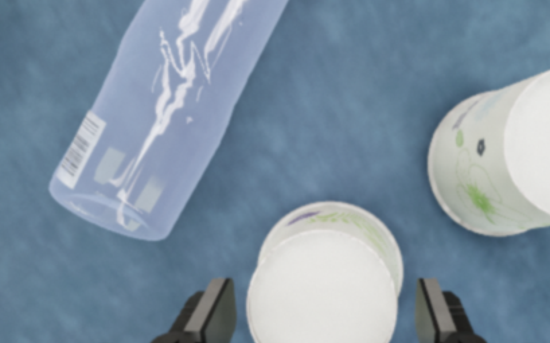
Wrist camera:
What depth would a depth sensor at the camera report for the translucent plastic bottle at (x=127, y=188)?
8.2 inches
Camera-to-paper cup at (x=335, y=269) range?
6.5 inches
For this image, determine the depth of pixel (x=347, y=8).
10.0 inches
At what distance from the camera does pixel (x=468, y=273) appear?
9.2 inches
